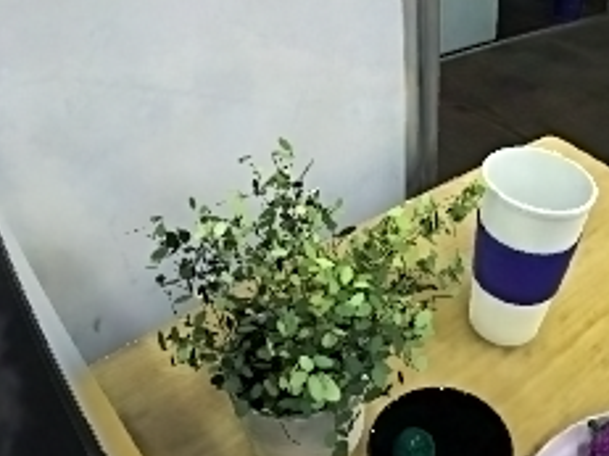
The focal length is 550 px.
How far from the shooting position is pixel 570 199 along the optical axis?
0.410m

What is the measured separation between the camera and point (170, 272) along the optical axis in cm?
54.9

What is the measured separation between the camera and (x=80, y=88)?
0.413m

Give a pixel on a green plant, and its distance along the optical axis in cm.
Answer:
(286, 380), 25.4 cm

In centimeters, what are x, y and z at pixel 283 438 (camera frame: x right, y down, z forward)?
(-1.4, 13.7, 33.8)

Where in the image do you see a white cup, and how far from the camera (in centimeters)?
[515, 296], 41.1 centimeters

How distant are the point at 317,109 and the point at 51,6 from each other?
0.953ft

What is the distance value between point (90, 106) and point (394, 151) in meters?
0.374

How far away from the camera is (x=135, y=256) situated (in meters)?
0.515

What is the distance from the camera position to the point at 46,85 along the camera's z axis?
1.292 feet

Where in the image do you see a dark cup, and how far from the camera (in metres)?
(462, 433), 0.297 metres

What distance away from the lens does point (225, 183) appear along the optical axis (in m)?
0.543

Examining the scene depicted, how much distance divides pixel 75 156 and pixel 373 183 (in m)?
0.364

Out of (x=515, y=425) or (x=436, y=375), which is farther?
(x=436, y=375)

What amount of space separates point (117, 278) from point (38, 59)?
226mm

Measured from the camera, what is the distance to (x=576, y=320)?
0.475 metres

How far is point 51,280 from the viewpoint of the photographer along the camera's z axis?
0.468 meters

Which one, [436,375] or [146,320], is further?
[146,320]

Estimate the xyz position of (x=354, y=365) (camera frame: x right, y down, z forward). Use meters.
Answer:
(0.028, 0.077, 0.301)
